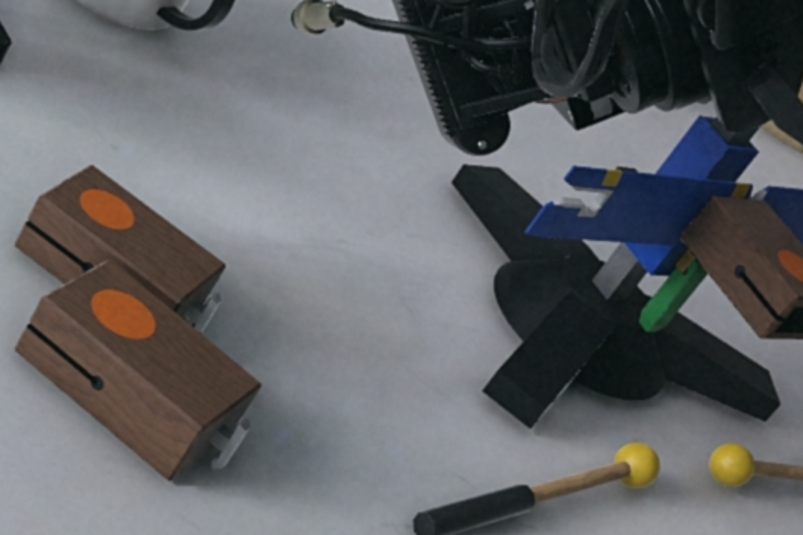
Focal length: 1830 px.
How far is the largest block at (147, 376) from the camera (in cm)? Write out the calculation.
Actual size ≈ 10.6 cm
Endpoints: (48, 293), (235, 449)
Size in pixels = √((235 − 48)² + (449 − 293)²) = 244 px
Depth = focal length × actual size ÷ size in pixels = 1830 × 10.6 ÷ 244 = 79.5 cm
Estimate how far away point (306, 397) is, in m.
0.885
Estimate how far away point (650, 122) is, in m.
1.351
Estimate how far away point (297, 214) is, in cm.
101.2
